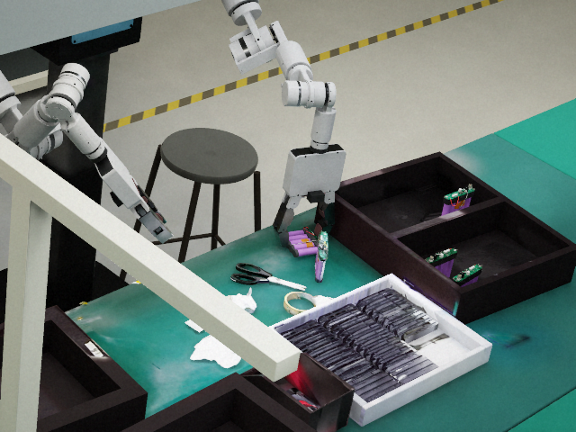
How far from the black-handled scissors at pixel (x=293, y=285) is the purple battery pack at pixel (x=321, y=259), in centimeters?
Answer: Just about 10 centimeters.
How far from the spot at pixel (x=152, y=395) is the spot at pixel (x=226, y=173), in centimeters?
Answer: Just about 131 centimeters.
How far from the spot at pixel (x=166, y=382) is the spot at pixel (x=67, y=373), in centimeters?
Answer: Just about 23 centimeters.
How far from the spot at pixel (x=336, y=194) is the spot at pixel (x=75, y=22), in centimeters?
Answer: Just about 136 centimeters.
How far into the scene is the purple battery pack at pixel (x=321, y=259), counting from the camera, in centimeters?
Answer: Estimated at 401 centimeters.
